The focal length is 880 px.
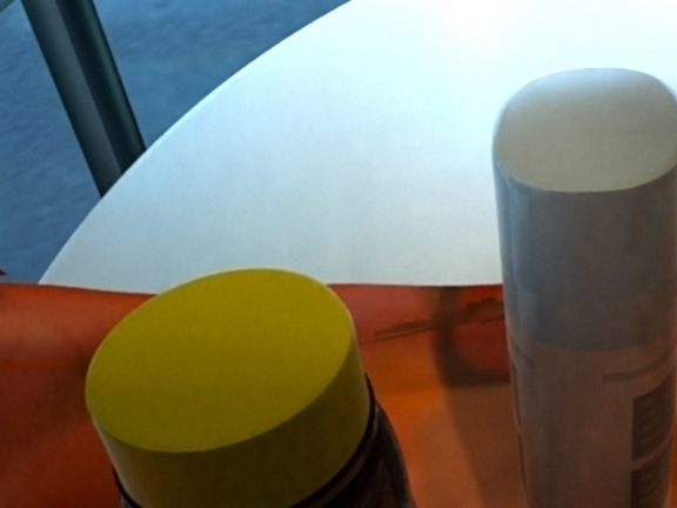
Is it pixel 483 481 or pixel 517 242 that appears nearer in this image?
pixel 517 242

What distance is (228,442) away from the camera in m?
0.111

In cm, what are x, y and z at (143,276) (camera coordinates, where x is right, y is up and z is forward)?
(-7.5, -0.9, 34.2)

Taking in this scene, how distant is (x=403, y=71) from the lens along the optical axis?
45.2 cm

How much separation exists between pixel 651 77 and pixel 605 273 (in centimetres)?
4.0

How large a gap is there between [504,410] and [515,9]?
0.320 m

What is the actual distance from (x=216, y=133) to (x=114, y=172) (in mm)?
1283

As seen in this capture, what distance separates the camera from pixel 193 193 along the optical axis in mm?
388

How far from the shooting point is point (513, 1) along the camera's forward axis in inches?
19.71

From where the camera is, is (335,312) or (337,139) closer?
(335,312)

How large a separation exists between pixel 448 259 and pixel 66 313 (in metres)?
0.177

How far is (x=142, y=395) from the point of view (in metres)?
0.121

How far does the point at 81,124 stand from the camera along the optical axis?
1.605 meters

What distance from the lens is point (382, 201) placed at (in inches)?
13.95

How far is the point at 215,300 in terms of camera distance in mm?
136

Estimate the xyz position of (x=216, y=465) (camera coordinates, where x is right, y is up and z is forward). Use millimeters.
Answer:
(-15, -27, 112)
